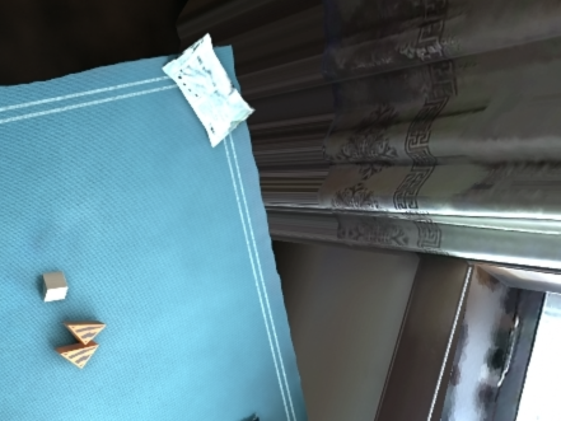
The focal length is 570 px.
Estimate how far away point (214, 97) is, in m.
0.920
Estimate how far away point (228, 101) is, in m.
0.935
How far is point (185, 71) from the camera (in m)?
0.891
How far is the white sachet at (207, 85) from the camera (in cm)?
90.1
